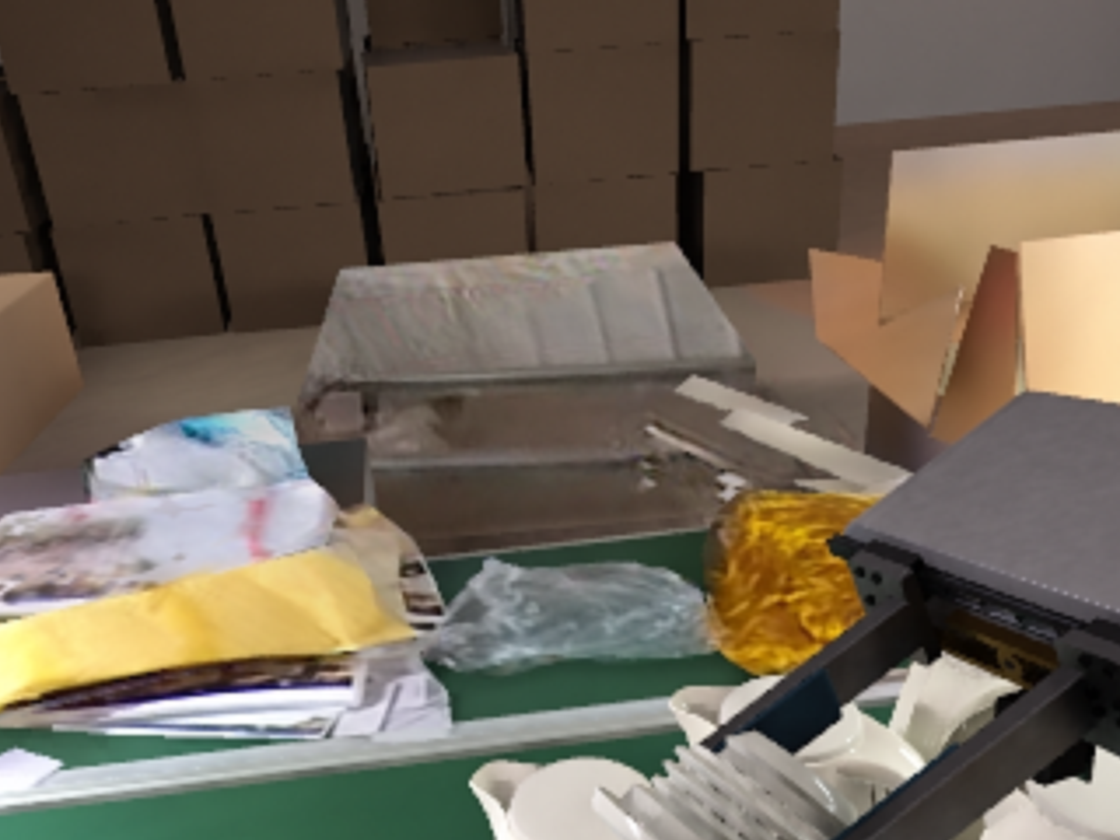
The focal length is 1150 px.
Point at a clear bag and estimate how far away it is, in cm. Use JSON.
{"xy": [628, 621], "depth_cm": 115.6}
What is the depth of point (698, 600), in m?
1.197
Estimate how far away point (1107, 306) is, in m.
1.346
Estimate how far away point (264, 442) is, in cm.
154.3
